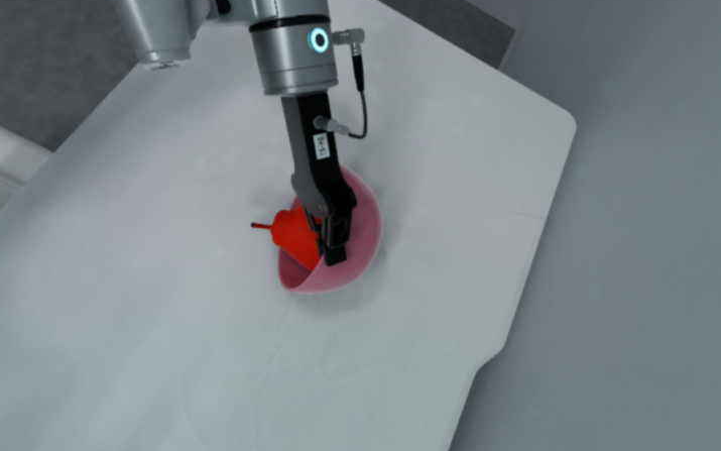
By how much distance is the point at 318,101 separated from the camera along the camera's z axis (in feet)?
0.869

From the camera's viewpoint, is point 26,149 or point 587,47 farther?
point 26,149

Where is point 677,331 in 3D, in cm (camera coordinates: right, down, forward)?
(24.3, 8.1, 28.5)

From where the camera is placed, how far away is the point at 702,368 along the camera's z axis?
0.838 feet

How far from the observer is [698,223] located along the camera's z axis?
12.35 inches

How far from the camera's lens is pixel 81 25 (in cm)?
127.2

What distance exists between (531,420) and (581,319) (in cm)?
11.5

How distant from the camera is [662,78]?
18.26 inches

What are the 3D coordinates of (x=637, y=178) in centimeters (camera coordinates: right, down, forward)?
(31.1, -5.3, 41.3)

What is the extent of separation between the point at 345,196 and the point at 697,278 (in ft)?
0.931

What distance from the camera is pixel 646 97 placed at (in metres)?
0.473

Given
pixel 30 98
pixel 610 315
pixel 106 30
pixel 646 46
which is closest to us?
pixel 610 315

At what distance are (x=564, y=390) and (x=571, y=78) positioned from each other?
64.7 centimetres

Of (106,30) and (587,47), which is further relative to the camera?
(106,30)

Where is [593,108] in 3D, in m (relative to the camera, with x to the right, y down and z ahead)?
(0.377, -0.190, 0.594)

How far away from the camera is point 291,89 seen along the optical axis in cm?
25.1

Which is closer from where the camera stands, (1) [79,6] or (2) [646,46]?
(2) [646,46]

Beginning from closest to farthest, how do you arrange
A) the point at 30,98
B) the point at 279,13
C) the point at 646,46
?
the point at 279,13
the point at 646,46
the point at 30,98

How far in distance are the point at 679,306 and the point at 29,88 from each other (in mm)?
1663

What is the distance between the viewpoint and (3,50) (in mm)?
1200

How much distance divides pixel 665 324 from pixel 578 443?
0.122m

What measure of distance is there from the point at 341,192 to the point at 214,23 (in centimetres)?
13.9

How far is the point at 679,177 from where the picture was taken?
35.8 centimetres
